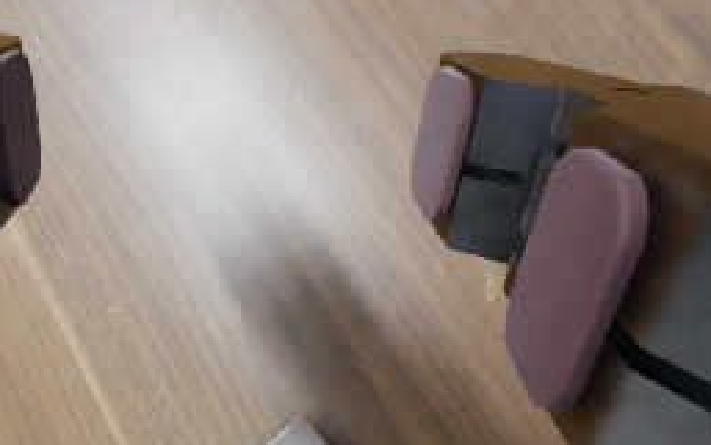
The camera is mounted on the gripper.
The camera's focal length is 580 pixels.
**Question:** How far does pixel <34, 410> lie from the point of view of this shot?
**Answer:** ~225 millimetres

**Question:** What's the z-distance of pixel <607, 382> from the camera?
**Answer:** ~68 millimetres

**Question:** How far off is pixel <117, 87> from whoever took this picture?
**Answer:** ~236 millimetres

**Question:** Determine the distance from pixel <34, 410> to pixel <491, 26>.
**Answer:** ~235 millimetres

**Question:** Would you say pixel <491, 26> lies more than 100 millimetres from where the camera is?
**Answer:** Yes

